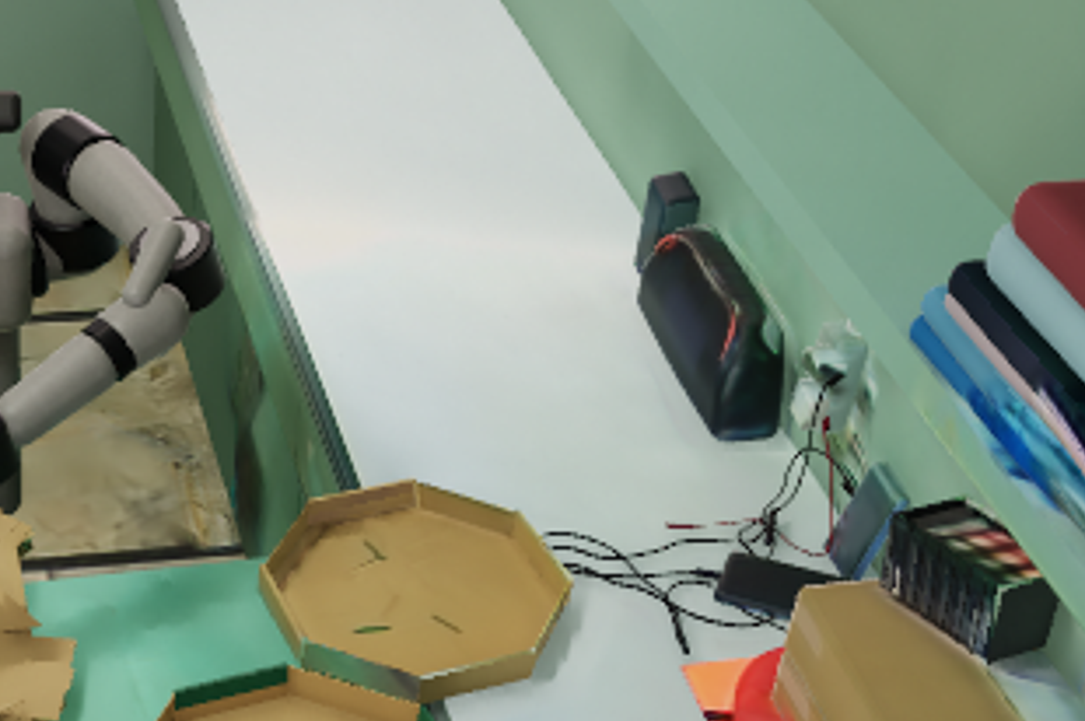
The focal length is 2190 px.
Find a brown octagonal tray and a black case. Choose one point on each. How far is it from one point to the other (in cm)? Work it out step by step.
Brown octagonal tray: pixel (435, 561), depth ~ 241.9 cm
Black case: pixel (729, 376), depth ~ 261.7 cm
Difference across the image ~ 41.3 cm
Depth difference = 261.7 - 241.9 = 19.8 cm
Straight-line distance = sqrt(difference across the image**2 + depth difference**2) = sqrt(41.3**2 + 19.8**2) = 45.8 cm
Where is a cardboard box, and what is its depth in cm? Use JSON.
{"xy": [876, 701], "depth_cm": 205.3}
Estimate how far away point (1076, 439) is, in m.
1.70
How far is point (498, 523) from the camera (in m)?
2.46
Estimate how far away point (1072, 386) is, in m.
1.72
